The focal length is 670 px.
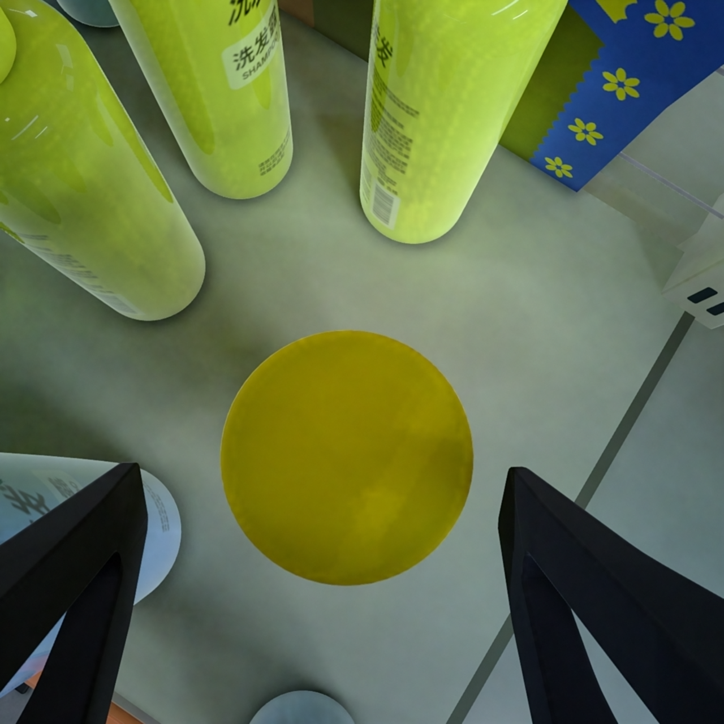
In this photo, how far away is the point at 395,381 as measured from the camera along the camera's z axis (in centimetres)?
10.6

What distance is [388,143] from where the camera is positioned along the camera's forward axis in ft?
0.74

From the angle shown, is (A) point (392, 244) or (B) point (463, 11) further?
(A) point (392, 244)

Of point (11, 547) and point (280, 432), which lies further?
point (280, 432)

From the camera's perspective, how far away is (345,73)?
0.32 meters

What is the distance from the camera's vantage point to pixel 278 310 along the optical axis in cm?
30.2

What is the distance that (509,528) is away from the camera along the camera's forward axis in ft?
0.37

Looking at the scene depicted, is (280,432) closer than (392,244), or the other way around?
(280,432)

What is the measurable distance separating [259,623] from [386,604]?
0.05 m

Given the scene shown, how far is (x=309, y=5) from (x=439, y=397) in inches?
10.57

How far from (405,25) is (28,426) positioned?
0.746 ft

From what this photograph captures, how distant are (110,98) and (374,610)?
21.7 cm

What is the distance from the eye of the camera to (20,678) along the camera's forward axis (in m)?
0.15

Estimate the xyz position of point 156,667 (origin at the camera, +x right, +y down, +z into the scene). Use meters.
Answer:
(-0.085, 0.126, 0.275)

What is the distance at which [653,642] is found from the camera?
0.07 m

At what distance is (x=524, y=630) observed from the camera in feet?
0.34

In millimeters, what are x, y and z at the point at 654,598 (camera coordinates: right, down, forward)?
(31, 25, 71)
